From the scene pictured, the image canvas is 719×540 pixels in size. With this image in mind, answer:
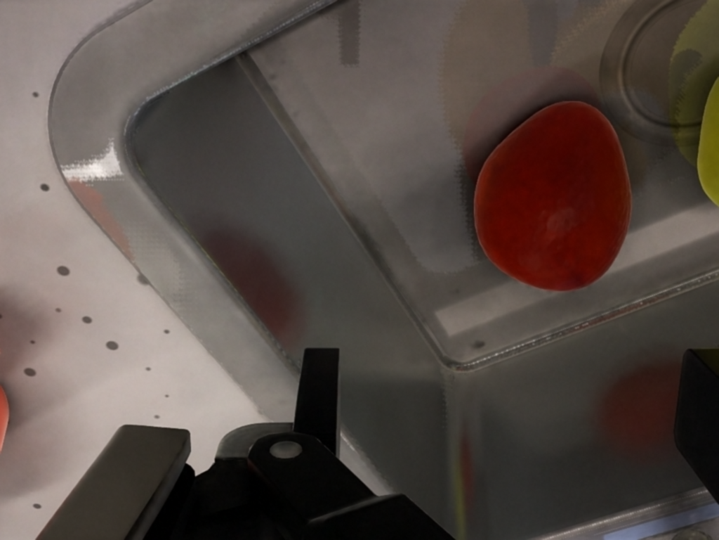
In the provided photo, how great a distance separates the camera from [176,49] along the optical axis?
5.75 inches

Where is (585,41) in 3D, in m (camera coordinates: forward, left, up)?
(0.213, -0.058, 0.059)

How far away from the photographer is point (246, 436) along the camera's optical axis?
0.432 ft

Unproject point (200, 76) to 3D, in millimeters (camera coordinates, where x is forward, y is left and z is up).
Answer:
(194, 37, 46)

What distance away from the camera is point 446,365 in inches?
11.03

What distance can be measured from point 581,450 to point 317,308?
9.2 cm

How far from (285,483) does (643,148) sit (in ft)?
0.539

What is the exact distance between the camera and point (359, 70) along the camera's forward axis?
219 mm

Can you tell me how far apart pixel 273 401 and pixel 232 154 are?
6.0 centimetres

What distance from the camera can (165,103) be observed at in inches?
6.84

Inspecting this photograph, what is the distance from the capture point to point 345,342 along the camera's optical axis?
22.0 centimetres

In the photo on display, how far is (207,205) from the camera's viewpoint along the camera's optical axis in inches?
7.10

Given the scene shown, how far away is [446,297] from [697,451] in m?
0.118

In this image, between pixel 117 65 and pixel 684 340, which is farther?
pixel 684 340

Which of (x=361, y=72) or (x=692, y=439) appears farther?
(x=361, y=72)

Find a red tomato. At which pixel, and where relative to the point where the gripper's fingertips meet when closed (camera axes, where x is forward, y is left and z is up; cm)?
(569, 211), offset (3.3, -2.2, 3.5)

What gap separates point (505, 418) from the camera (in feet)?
0.857

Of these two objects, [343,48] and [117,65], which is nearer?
[117,65]
